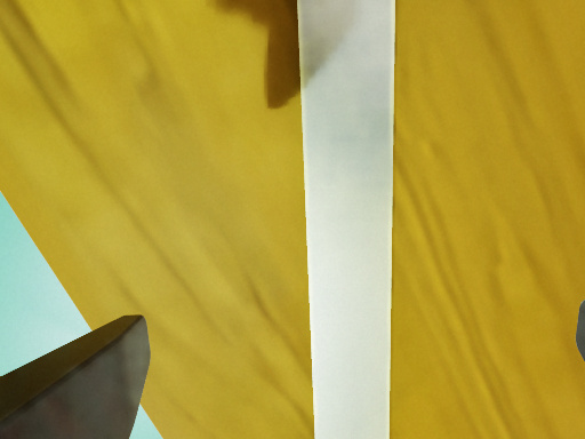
<question>In its own camera frame, must the tool tip rise or drop to point straight at the ruler at (x=354, y=405)?</question>
<answer>down</answer>
<question>Quick one: lateral offset from the jaws to the spot at pixel (x=361, y=172)? (Unit: mm) Leave out the unit. Count right as positive.</question>
<answer>+6</answer>
<question>For the fingertips, which is closer: the spot at pixel (x=373, y=151) or the spot at pixel (x=354, y=420)?</question>
<answer>spot at pixel (x=373, y=151)</answer>
<question>What's the approach distance from the fingertips to the ruler at (x=354, y=405)? (Unit: mm) Leave out the unit.</question>
<answer>62</answer>
<question>To get the spot at pixel (x=361, y=172) straight ahead of the gripper, up or down in its camera view?</question>
<answer>up</answer>
<question>Determine if the end effector, advanced 40mm along its pointing direction, would still be short of the spot at pixel (x=361, y=172).</question>
<answer>Yep.</answer>
